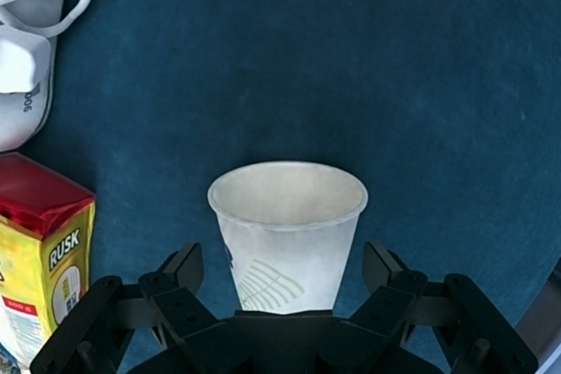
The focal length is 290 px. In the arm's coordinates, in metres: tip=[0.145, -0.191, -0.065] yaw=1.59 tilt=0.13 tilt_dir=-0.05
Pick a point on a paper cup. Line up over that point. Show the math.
Paper cup: at (286, 214)
Where the gripper would land: (283, 231)
Offset right in the picture ≈ 0.001 m
Offset up in the picture ≈ 0.011 m
Picture right, in the arm's axes = (cos(yaw), sin(yaw)) = (cos(1.59), sin(1.59)) = (-0.019, 1.000)
Picture up, in the arm's axes = (-sin(yaw), cos(yaw)) = (-1.000, -0.019)
Move = offset right · picture right + offset up · picture up = 0.001 · (-0.019, 1.000) + 0.011 · (-1.000, -0.019) = (-0.011, 0.001) m
New position = tip + move = (0.145, -0.191) + (-0.011, 0.001) = (0.134, -0.190) m
Length of the move = √((-0.011)² + 0.001²) = 0.011 m
Lined up already (within 0.02 m)? 0.011 < 0.02, so yes
